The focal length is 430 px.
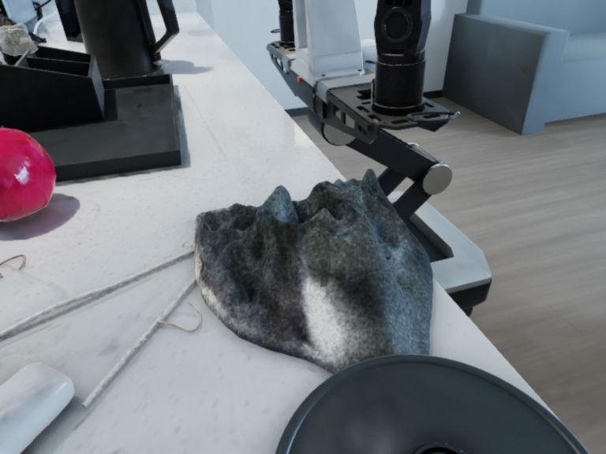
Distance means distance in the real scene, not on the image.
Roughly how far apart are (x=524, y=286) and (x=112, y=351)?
1523 mm

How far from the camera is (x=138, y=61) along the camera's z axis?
0.777 m

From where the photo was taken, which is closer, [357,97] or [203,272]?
[203,272]

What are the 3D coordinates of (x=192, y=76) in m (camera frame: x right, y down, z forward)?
(-0.204, -0.280, 0.789)

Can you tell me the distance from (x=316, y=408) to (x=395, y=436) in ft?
0.115

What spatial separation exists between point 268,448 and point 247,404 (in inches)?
1.01

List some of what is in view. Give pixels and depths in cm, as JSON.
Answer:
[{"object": "tea bag", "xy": [18, 37], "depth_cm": 60.4}, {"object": "black tray", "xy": [133, 104], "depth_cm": 63.6}]

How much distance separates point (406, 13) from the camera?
0.619 m

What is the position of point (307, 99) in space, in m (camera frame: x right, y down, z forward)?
(0.010, -0.289, 0.968)

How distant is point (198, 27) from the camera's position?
128.1 centimetres

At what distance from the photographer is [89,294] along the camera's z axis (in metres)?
0.283

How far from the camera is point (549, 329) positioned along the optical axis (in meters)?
1.315

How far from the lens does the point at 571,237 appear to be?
1.717 metres

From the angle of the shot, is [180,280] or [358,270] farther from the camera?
[180,280]

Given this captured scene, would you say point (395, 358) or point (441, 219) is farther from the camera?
point (441, 219)

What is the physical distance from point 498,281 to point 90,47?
1.402 metres

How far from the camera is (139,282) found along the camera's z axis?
299 mm

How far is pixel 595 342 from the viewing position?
1269 millimetres
